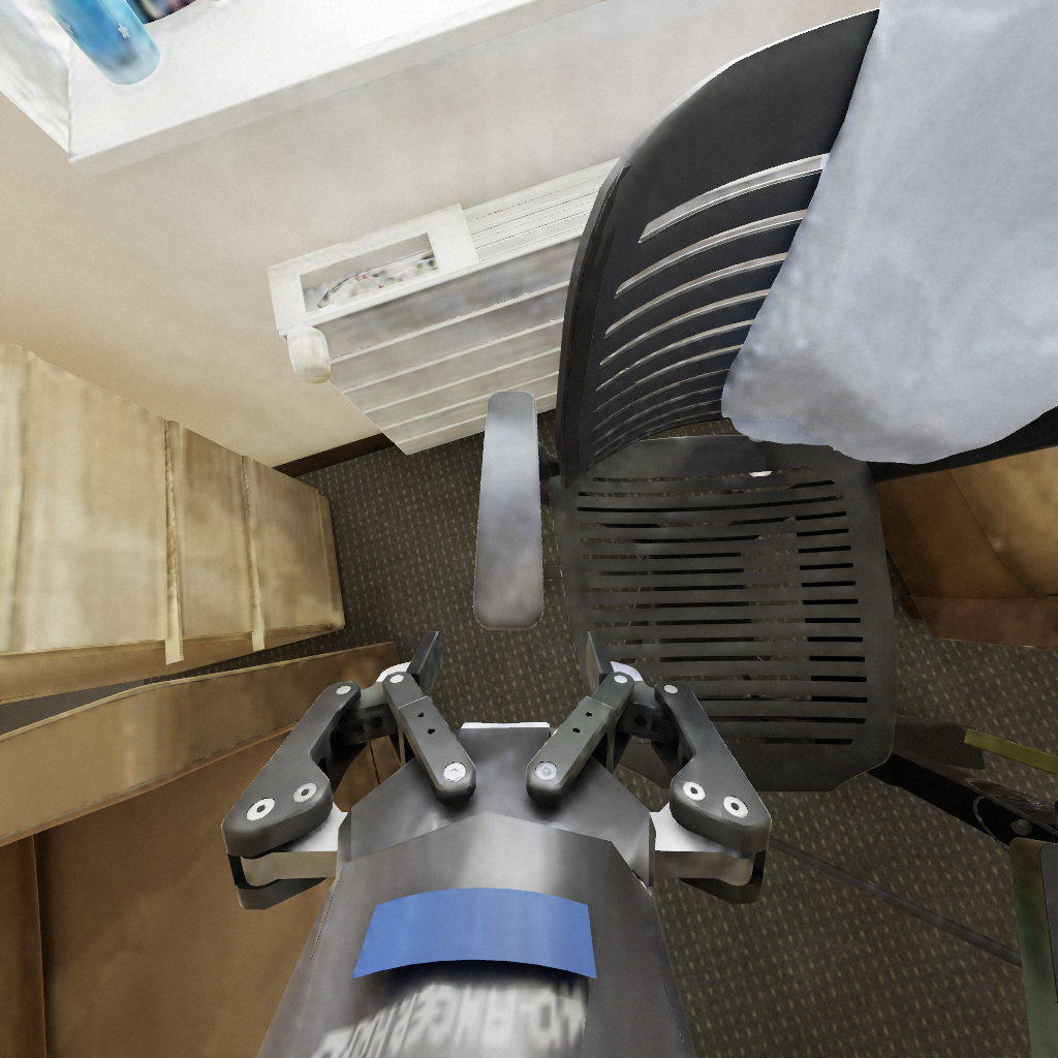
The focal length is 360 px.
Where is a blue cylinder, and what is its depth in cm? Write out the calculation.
Position in the image: (99, 25)
Edge pixels: (80, 49), (130, 6)
Size in the image = √((130 − 80)² + (49 − 6)²) = 66 px
Physical size ≈ 6.9 cm
Depth = focal length × physical size ÷ size in the image = 360 × 6.9 ÷ 66 = 37.6 cm
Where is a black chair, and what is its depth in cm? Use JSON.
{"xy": [689, 160], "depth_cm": 20.6}
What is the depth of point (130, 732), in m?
0.370
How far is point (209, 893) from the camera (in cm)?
54.1
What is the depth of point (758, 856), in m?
0.095
